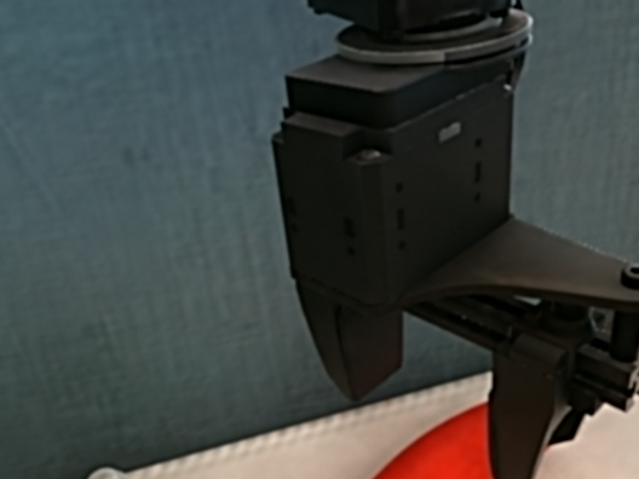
Distance of the red sausage at (455,462) from the lens?
Answer: 20.5 cm
How much distance separates the camera from pixel (472,241)?
Answer: 14.6 cm
Say how far the red sausage at (455,462) is from pixel (581,117).
Answer: 14.4 cm
